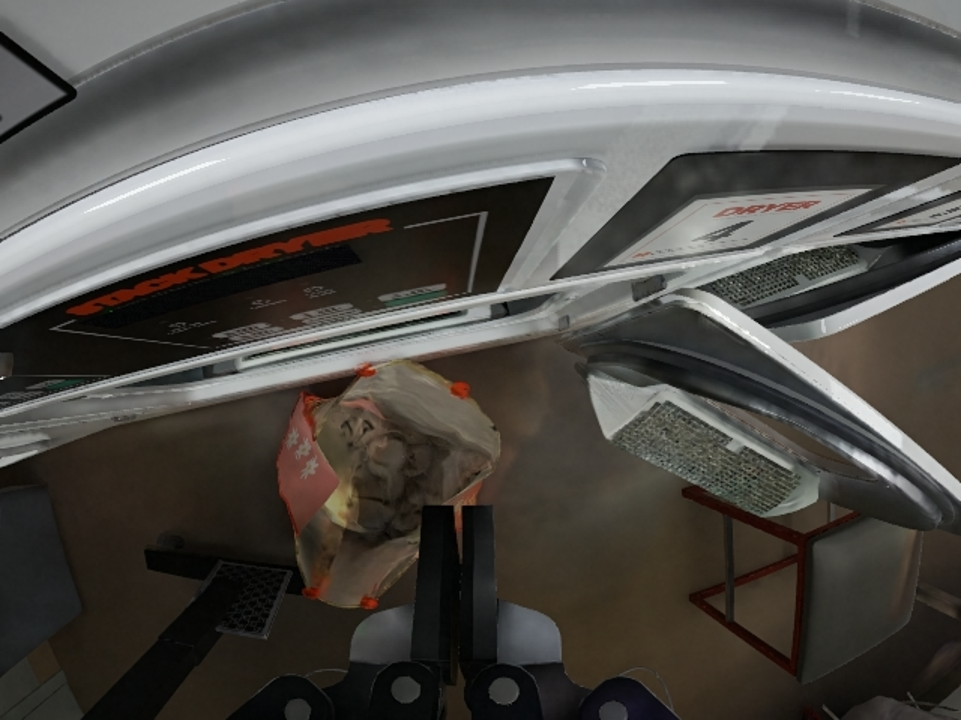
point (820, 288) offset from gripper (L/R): 0.325 m right.
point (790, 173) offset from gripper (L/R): 0.083 m right.
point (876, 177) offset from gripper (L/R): 0.126 m right.
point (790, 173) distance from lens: 0.102 m.
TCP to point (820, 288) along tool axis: 0.280 m.
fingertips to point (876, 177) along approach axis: 0.056 m.
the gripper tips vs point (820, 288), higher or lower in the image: Lower.
